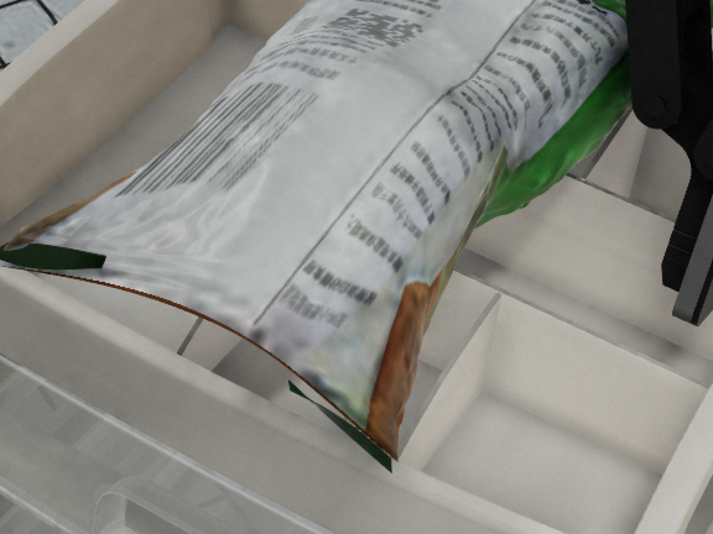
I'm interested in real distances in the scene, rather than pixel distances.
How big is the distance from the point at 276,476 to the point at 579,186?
0.366 feet

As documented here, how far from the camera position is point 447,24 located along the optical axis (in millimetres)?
401

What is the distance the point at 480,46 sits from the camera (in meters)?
0.398

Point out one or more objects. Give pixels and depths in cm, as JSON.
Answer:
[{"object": "snack bag", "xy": [295, 255], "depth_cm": 34.3}]

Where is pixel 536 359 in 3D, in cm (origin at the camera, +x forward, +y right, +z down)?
(41.4, 4.5, 2.3)

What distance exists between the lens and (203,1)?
0.517m

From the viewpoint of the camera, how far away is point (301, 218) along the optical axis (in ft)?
1.138

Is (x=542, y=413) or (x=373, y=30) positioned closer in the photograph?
(x=373, y=30)

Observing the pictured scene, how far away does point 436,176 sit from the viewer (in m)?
0.359

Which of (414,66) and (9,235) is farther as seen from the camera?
(9,235)

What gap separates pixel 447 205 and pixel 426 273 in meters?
0.016

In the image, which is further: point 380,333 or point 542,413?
point 542,413

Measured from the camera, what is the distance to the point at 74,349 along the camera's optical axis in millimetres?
415

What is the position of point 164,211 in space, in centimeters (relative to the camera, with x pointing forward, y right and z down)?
(35.3, -4.1, -1.2)

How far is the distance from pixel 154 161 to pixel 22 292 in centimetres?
7.0

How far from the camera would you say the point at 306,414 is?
42.0 centimetres

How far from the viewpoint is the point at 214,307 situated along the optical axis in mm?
339
